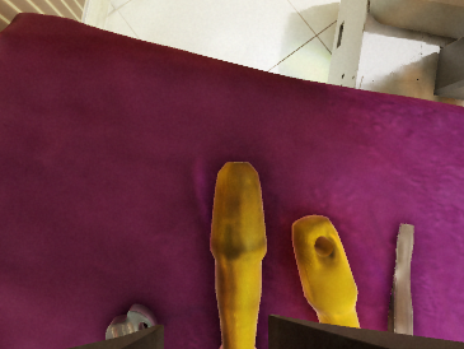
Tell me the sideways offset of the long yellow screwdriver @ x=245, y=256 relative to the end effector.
0.013 meters right
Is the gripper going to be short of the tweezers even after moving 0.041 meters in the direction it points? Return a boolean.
false
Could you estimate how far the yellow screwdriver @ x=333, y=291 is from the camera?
0.123 meters
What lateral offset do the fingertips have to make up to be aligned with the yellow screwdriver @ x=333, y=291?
0.052 meters right
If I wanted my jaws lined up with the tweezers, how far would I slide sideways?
0.090 meters right
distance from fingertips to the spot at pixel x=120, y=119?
0.112 meters
